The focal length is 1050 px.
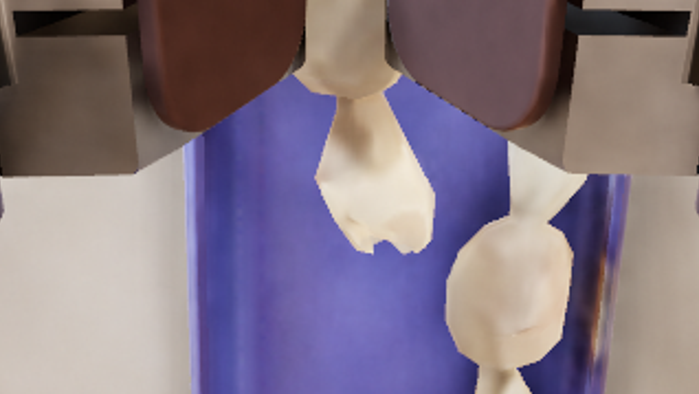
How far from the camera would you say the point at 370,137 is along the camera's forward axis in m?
0.156

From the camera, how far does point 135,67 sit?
106mm

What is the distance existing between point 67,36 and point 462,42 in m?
0.043

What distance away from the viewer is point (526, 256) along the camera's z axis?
0.180m

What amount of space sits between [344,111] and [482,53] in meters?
0.044

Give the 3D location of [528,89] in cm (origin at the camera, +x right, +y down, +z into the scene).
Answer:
(1.9, -1.1, 11.0)

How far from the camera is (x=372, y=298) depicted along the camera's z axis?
19.9 centimetres

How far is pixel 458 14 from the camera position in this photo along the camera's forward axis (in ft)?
0.390

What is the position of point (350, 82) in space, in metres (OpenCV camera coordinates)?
(0.000, -0.015, 0.144)

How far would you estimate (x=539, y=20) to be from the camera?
10.6cm

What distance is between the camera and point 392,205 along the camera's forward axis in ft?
0.521

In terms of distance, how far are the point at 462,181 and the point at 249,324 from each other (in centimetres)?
4.9

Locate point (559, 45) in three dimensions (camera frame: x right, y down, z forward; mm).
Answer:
(21, -15, 108)

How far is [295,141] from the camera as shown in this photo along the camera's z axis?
18.9cm

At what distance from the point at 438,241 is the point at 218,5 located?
0.303 ft

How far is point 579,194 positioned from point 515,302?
0.088ft

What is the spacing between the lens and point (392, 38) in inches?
5.25
